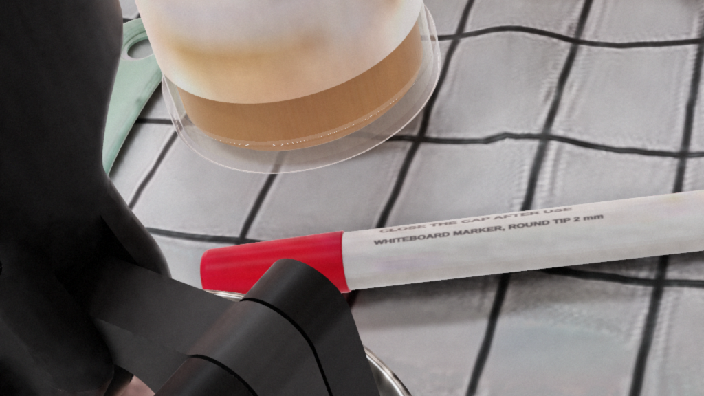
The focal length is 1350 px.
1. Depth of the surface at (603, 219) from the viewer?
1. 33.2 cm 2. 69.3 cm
1. 33.2 cm
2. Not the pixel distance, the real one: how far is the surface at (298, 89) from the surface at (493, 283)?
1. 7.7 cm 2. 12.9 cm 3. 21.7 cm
1. 7.7 cm
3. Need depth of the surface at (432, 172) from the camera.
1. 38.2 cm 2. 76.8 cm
1. 38.2 cm
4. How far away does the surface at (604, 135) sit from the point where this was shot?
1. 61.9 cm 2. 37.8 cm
2. 37.8 cm
